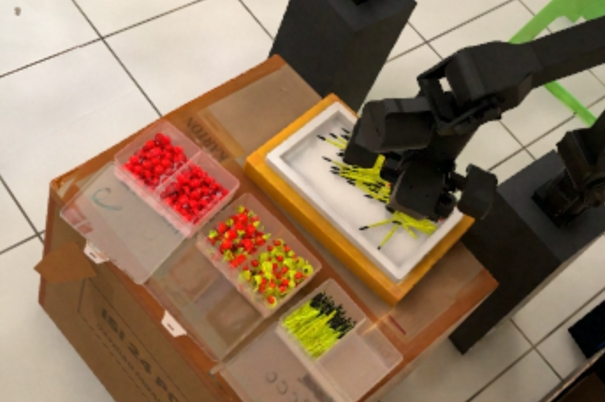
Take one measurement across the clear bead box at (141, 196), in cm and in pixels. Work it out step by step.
True size ≈ 13.6 cm
Edge pixels: (109, 161), (183, 240)
Apparent size = √((183 − 109)² + (240 − 161)²) = 108 px
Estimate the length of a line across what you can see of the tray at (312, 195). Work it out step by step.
True size ≈ 26.7 cm
Edge pixels: (285, 128), (433, 264)
Apparent size = √((433 − 285)² + (264 − 128)²) = 201 px
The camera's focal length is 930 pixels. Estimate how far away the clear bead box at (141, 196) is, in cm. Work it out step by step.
Distance = focal length × true size ÷ apparent size = 930 × 13.6 ÷ 108 = 117.1 cm
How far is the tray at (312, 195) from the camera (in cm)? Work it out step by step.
Distance = focal length × true size ÷ apparent size = 930 × 26.7 ÷ 201 = 123.5 cm
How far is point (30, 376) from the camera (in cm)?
134.6
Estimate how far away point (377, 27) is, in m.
1.474
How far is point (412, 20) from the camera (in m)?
1.983
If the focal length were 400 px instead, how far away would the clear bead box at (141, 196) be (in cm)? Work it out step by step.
Distance = focal length × true size ÷ apparent size = 400 × 13.6 ÷ 108 = 50.4 cm
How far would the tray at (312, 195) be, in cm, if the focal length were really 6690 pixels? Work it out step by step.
Distance = focal length × true size ÷ apparent size = 6690 × 26.7 ÷ 201 = 888.7 cm
